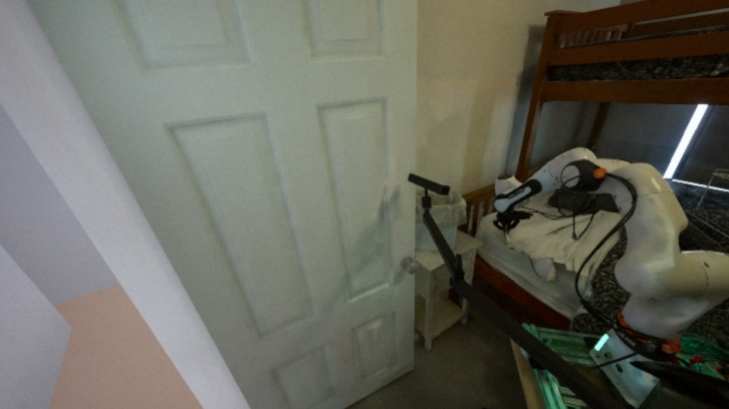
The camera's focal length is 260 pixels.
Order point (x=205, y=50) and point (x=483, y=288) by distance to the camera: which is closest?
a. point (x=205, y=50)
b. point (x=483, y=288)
a
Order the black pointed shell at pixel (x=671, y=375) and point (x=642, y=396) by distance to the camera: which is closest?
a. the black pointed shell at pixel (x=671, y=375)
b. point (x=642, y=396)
a
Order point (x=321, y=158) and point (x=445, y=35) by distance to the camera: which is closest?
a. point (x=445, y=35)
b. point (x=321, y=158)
b
